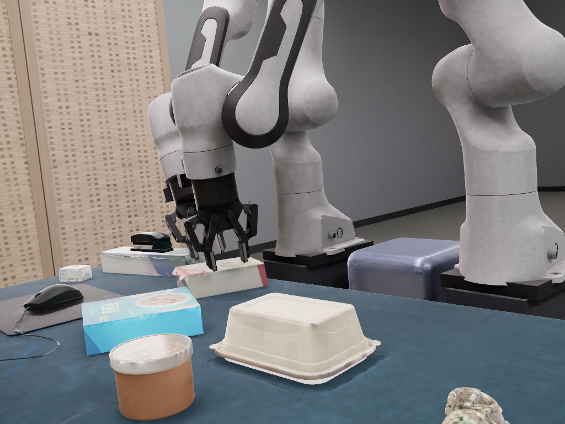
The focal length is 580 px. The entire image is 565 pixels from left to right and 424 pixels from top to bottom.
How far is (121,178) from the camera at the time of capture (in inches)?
74.15

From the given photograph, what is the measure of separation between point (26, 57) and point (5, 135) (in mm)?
240

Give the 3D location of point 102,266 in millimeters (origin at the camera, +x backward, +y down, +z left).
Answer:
(-1373, 130, 429)

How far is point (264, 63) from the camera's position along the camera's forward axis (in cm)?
83.7

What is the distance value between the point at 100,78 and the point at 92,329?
4.070 ft

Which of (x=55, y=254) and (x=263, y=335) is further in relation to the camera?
(x=55, y=254)

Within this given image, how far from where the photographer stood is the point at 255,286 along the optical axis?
42.66 inches

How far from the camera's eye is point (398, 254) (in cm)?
114.1

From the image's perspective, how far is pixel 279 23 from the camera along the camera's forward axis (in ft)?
2.73

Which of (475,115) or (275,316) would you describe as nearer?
(275,316)

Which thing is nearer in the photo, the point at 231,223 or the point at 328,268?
the point at 231,223

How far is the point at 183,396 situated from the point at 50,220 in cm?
130.0

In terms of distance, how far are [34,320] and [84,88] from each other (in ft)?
3.32

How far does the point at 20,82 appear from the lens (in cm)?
165.6

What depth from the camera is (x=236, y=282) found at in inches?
42.05

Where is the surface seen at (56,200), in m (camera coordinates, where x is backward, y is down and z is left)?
(-1.741, -0.034, 0.684)

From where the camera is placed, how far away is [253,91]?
836 millimetres
